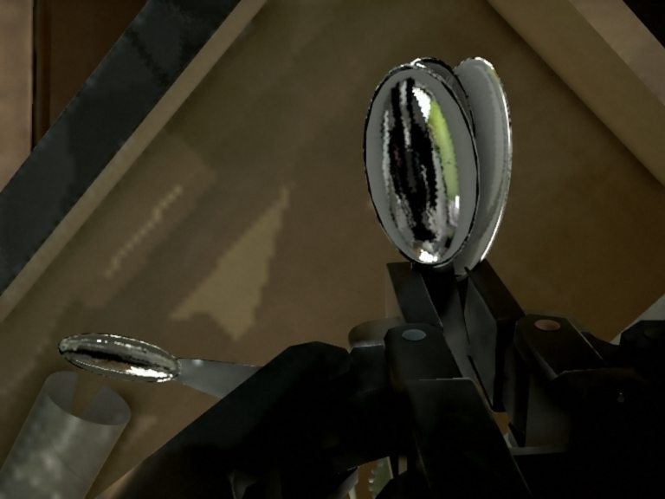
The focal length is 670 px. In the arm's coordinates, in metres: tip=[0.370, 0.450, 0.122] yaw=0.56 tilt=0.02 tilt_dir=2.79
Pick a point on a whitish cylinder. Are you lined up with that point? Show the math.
Whitish cylinder: at (29, 471)
Where the gripper would land: (369, 156)
Offset right in the image ≈ -0.184 m
Offset up in the image ≈ -0.150 m
Image right, in the arm's axes = (cos(yaw), sin(yaw)) = (cos(0.56), sin(0.56)) = (0.847, 0.531)
Image up, in the arm's axes = (-sin(yaw), cos(yaw)) = (-0.531, 0.847)
Move = offset right × image right + offset up × image up = -0.184 × (0.847, 0.531) + (-0.150) × (-0.531, 0.847) = (-0.076, -0.225) m
New position = tip + move = (0.370, 0.450) + (-0.076, -0.225) = (0.294, 0.225) m
Distance to move = √((-0.076)² + (-0.225)²) = 0.237 m
Lined up (within 0.02 m)? 0.237 ≥ 0.02, so no
